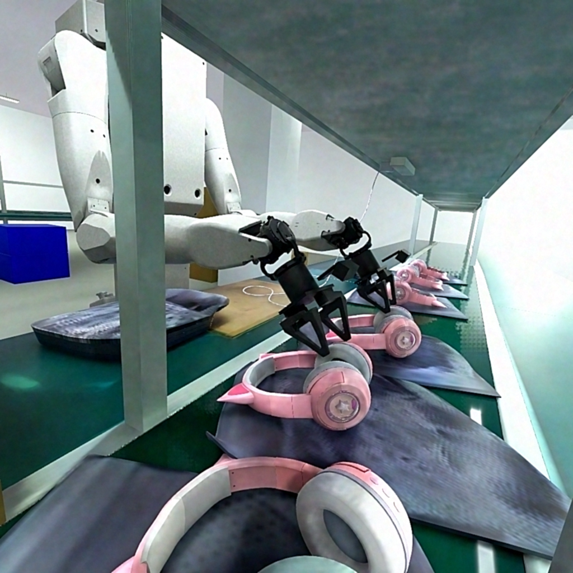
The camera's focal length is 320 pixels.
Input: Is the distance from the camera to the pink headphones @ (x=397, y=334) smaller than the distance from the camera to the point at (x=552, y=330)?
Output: Yep.
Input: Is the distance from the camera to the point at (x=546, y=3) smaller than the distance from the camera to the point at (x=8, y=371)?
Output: Yep.
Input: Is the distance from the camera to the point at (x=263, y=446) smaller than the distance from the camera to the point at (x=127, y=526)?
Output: Nope.
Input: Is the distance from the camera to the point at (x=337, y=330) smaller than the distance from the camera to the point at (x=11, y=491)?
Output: Nope.
